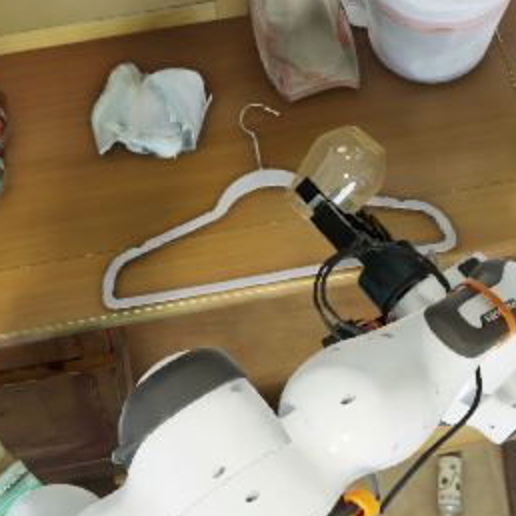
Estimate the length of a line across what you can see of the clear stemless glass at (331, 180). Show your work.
Physical span ≈ 11.5 cm
Edges: (299, 213), (372, 140)
Apparent span = sqrt((372 - 299)^2 + (213 - 140)^2) = 103 px
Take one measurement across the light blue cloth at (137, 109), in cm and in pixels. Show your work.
Physical span ≈ 14.1 cm
Edges: (94, 106), (203, 114)
Apparent span = sqrt((203 - 94)^2 + (114 - 106)^2) = 109 px
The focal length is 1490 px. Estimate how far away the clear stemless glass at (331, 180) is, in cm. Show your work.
Depth = focal length * physical span / apparent span = 1490 * 11.5 / 103 = 166.4 cm
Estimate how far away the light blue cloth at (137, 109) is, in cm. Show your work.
Depth = focal length * physical span / apparent span = 1490 * 14.1 / 109 = 192.7 cm
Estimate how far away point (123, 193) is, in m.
1.875
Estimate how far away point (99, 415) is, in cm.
230.3
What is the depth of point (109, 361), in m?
2.065
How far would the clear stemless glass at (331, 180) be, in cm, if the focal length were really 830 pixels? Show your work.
Depth = focal length * physical span / apparent span = 830 * 11.5 / 103 = 92.7 cm
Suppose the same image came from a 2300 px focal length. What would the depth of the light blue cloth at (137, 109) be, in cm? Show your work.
Depth = focal length * physical span / apparent span = 2300 * 14.1 / 109 = 297.5 cm
